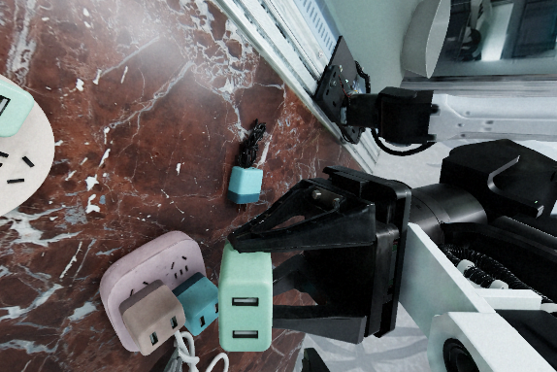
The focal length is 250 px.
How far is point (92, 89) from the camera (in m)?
0.205
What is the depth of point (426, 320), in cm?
13.0
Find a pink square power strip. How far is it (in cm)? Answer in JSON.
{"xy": [163, 256], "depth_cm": 24.7}
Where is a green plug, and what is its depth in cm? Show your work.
Pixel: (254, 326)
Opposite edges: (218, 294), (272, 294)
Apparent size = 272 − 218 = 54 px
Physical size ≈ 2.5 cm
Distance from the camera = focal length × physical size / apparent size = 250 × 2.5 / 54 = 11.6 cm
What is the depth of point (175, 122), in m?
0.263
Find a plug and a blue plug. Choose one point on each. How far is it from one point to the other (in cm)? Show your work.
Plug: pixel (147, 330), depth ≈ 19.7 cm
Blue plug: pixel (246, 186), depth ≈ 32.0 cm
Offset across the image ≈ 12.4 cm
Depth offset = 32.0 − 19.7 = 12.3 cm
Distance = √(offset across the image² + depth offset²) = √(12.4² + 12.3²) = 17.5 cm
